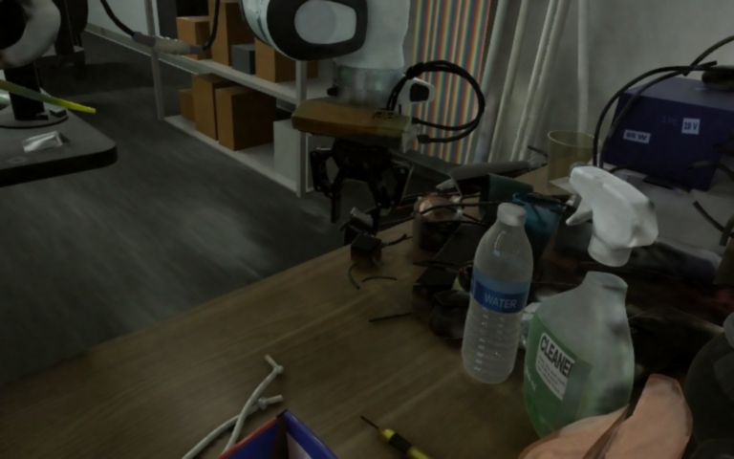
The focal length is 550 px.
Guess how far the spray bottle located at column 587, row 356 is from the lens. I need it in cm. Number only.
46.3
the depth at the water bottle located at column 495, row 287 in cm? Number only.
53.9
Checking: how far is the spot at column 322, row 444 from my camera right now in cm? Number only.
23.4
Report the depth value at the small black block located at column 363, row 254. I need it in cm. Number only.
78.9
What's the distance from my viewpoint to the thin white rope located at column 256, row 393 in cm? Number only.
54.8
